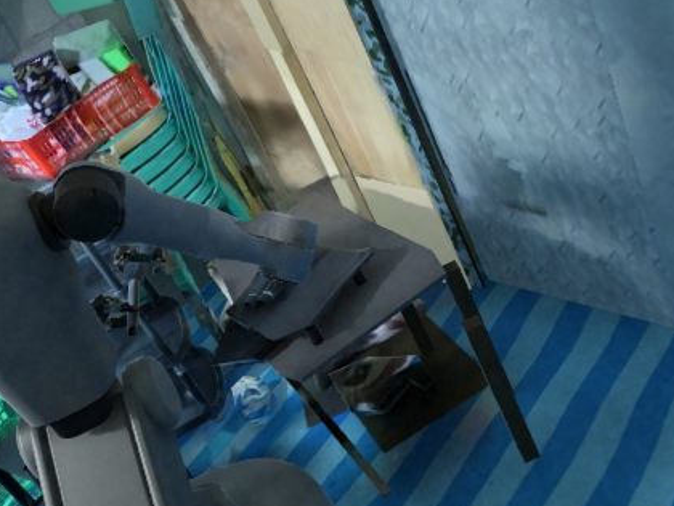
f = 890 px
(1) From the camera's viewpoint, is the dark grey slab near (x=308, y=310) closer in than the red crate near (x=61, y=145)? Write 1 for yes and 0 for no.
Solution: 1
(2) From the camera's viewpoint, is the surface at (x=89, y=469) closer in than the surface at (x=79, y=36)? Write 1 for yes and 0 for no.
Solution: 1
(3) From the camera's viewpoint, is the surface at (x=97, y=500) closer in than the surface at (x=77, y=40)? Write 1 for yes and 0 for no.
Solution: 1
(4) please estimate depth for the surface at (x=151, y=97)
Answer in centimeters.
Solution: Looks like 254 cm.
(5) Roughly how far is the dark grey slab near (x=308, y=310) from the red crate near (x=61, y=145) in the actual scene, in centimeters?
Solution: Around 95 cm.
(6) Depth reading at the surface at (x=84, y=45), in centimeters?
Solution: The camera is 240 cm from the surface at (x=84, y=45).
